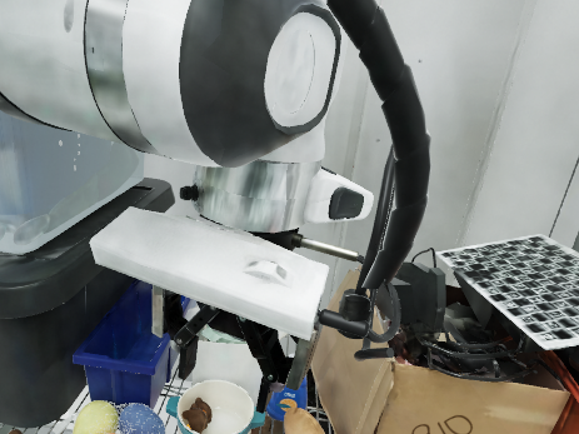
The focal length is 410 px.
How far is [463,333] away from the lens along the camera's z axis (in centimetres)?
73.7

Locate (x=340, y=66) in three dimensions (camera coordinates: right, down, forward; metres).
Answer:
(0.029, -0.089, 0.256)

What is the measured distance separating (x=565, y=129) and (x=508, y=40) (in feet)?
1.348

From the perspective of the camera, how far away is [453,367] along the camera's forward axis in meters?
0.661

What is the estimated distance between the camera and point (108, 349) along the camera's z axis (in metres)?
0.704

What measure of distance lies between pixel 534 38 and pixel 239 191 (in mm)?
1369

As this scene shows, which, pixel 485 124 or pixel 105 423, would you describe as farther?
pixel 485 124

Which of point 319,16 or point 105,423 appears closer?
point 319,16

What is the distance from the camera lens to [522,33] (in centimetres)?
136.0

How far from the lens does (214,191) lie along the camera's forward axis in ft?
0.853

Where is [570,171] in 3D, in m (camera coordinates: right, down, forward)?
(0.667, -0.105, 1.073)

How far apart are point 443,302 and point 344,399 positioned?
22.9cm

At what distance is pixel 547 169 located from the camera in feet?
3.811

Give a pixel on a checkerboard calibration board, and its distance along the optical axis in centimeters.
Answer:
[548,278], 67.3 centimeters

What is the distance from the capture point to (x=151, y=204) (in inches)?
32.86

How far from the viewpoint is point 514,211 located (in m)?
1.280

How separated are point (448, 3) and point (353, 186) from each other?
4.183 feet

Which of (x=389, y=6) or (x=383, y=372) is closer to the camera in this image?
(x=383, y=372)
